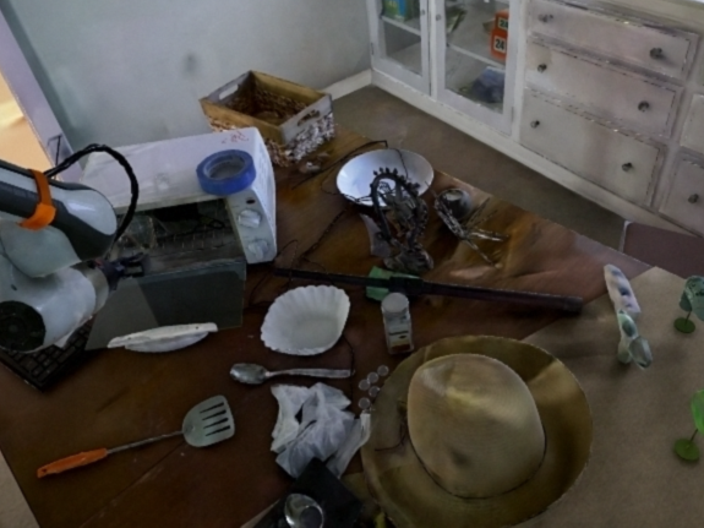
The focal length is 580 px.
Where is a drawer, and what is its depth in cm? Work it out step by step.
Position in the image: (667, 55)
Edges: (605, 54), (617, 13)
Size in the image = sqrt((617 - 605)^2 + (54 - 13)^2) = 43 px
Physical size ≈ 14.5 cm
Depth = focal length * physical size / size in the image = 580 * 14.5 / 43 = 195.6 cm
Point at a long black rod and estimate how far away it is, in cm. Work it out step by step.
Position in the image: (430, 289)
Edges: (333, 281), (582, 307)
Size in the image = sqrt((582 - 333)^2 + (307 - 281)^2) = 250 px
Physical size ≈ 44.3 cm
Depth = focal length * physical size / size in the image = 580 * 44.3 / 250 = 102.8 cm
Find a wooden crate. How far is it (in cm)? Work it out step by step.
Position in the image: (309, 110)
Edges: (202, 98), (330, 137)
Size in the image = sqrt((330 - 202)^2 + (137 - 98)^2) = 134 px
Physical size ≈ 35.6 cm
Depth = focal length * physical size / size in the image = 580 * 35.6 / 134 = 154.1 cm
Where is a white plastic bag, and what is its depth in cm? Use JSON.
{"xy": [332, 413], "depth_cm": 88.8}
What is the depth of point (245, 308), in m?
1.091
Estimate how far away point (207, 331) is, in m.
1.024
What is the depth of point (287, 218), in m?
1.296
